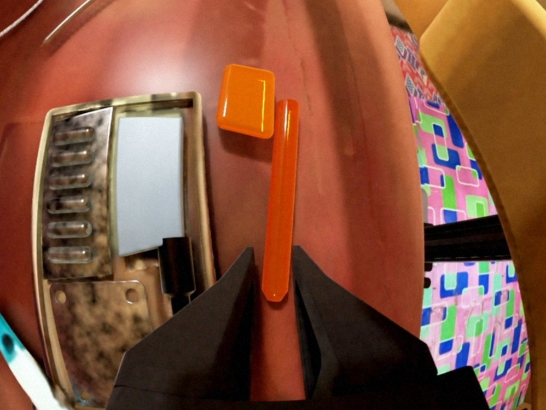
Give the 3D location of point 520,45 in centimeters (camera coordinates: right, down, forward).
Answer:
(1.9, -1.2, 1.2)

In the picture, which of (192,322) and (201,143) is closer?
(192,322)

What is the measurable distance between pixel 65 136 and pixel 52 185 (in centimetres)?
2.3

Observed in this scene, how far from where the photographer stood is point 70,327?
9.1 centimetres

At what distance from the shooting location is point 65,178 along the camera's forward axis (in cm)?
9.5

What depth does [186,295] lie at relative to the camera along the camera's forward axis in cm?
10.1

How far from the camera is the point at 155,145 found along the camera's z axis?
0.11 metres

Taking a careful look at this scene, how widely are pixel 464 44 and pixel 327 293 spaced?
2.53 inches

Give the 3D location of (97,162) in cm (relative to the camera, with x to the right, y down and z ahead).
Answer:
(-8.0, -1.9, 10.5)

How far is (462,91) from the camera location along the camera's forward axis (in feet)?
0.06

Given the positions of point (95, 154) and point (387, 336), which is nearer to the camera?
point (387, 336)

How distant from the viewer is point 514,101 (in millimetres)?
14

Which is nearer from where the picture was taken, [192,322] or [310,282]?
[192,322]

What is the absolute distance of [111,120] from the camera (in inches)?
4.30

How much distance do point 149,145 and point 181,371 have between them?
0.09m

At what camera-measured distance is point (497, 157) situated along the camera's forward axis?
0.057 feet

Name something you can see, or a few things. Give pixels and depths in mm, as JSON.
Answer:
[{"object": "guitar bridge", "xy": [83, 167], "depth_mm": 103}, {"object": "metal neck plate", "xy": [90, 319], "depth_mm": 94}, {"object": "white paint brush", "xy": [34, 374], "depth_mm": 76}]

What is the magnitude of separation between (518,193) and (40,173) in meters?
0.16
